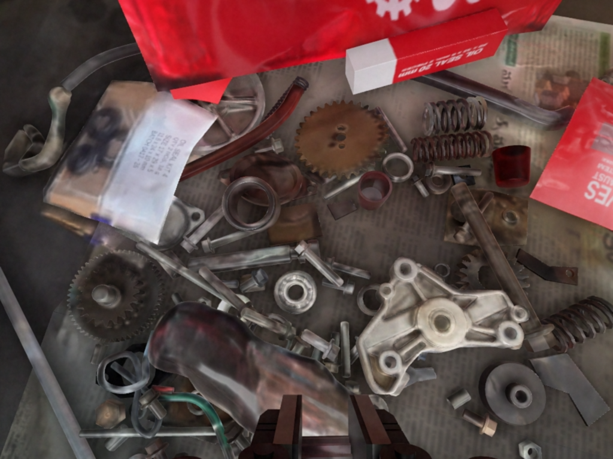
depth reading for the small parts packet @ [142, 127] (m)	0.264
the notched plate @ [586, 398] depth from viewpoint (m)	0.225
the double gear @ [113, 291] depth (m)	0.229
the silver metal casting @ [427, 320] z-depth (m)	0.209
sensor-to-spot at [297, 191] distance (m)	0.262
